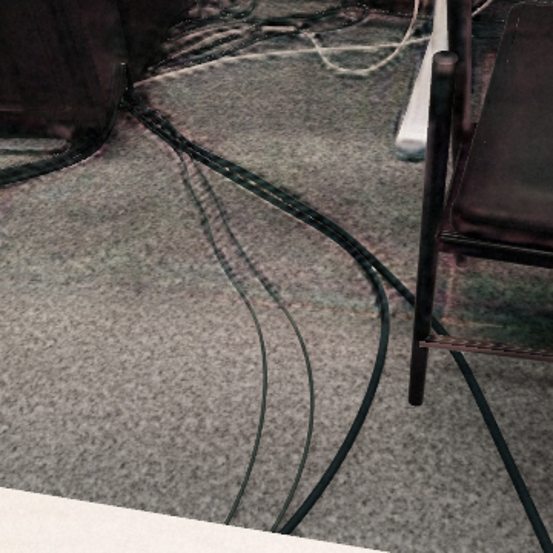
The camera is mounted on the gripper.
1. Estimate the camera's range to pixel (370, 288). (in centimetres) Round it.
114 cm
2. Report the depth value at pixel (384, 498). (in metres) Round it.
0.88 m
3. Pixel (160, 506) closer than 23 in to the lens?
No
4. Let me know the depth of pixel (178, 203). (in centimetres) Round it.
134 cm
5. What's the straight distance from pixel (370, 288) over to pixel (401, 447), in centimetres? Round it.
30 cm
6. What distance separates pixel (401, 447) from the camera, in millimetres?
926 mm
